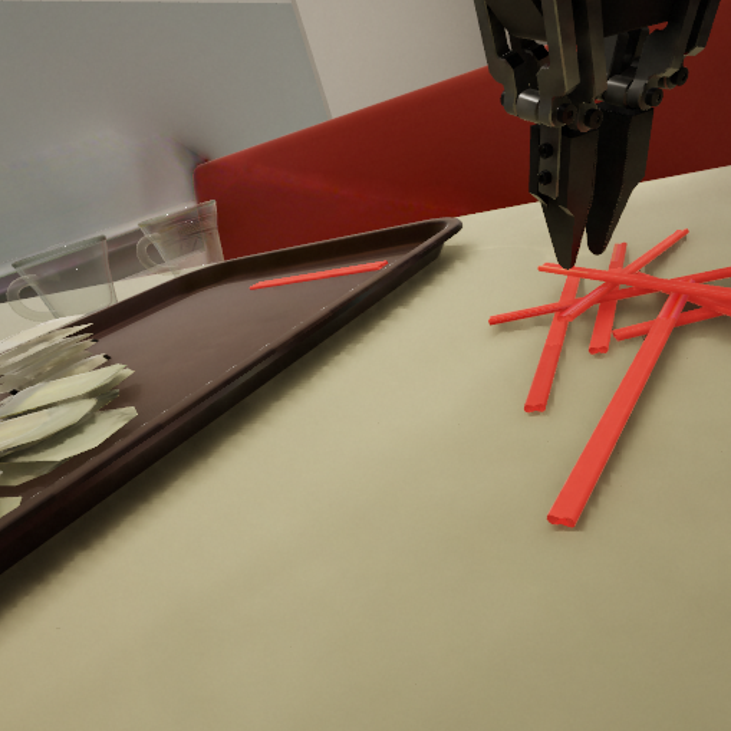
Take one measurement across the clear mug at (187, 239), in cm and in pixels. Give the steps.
Real size ≈ 9.0 cm
Endpoints: (136, 255), (218, 231)
Size in pixels = √((218 - 136)² + (255 - 231)²) = 85 px
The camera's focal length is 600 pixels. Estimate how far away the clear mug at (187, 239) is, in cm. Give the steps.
Distance = focal length × real size / size in pixels = 600 × 9.0 / 85 = 63.5 cm
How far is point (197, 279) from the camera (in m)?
0.564
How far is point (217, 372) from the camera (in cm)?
30.0
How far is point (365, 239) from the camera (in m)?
0.476
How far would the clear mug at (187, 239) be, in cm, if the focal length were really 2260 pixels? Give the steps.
Distance = focal length × real size / size in pixels = 2260 × 9.0 / 85 = 239.3 cm
